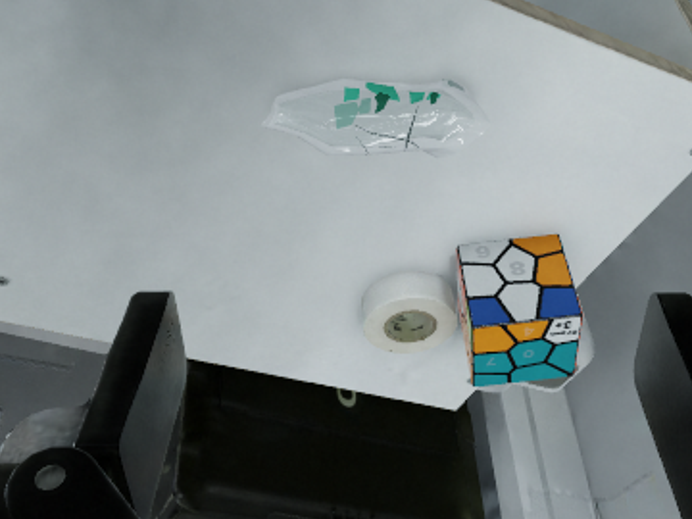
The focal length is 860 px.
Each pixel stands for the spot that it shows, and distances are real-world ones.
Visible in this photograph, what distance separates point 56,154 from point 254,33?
0.387ft

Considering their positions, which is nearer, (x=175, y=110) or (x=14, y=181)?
(x=175, y=110)

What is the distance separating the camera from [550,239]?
1.541 ft

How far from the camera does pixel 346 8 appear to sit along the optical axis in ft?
1.18

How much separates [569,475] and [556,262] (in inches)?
39.34

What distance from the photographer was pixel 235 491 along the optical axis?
1178 mm

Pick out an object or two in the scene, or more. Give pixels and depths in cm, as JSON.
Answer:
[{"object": "puzzle cube", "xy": [523, 279], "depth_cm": 45.4}]

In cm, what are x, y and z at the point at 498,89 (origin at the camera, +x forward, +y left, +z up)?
(39.6, -7.1, 7.9)

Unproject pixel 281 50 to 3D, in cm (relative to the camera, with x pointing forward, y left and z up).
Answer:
(37.5, 2.8, 9.1)

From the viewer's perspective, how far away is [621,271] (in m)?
1.45

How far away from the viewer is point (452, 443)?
1.39 meters

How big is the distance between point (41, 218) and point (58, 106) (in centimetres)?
7.6

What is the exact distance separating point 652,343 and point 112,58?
0.29 meters

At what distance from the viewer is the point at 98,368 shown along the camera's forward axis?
147.6 centimetres

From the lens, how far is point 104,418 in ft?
0.43

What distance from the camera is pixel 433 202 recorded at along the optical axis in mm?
451

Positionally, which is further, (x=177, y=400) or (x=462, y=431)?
(x=462, y=431)

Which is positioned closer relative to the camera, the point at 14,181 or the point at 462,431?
the point at 14,181
